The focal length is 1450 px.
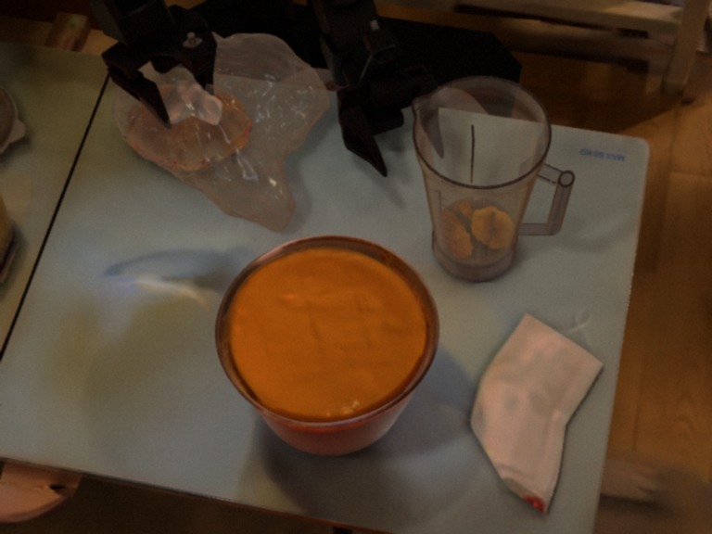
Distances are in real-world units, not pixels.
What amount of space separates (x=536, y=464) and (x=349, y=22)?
21.11 inches

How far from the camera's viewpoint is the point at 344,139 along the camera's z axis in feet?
5.252

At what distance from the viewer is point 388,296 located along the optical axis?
1378 mm

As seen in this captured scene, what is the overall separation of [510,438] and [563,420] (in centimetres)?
5.7

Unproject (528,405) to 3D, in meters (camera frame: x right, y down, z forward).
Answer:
(0.175, 0.140, 1.465)

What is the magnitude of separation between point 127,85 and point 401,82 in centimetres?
29.6

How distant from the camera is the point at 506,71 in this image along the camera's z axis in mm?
2434

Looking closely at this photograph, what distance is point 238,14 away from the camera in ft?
8.277

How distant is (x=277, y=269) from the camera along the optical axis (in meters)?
1.397

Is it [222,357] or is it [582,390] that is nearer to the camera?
[222,357]

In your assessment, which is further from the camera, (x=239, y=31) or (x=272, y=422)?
(x=239, y=31)

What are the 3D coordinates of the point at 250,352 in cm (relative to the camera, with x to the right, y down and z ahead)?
(-9.8, 8.0, 135.2)

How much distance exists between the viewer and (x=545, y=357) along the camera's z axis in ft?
4.900

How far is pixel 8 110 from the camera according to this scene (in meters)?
1.645

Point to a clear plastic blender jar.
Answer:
(483, 117)

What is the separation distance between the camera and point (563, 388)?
4.836 feet

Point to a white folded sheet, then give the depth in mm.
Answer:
(531, 416), 1459 mm

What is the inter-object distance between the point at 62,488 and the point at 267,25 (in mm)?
829
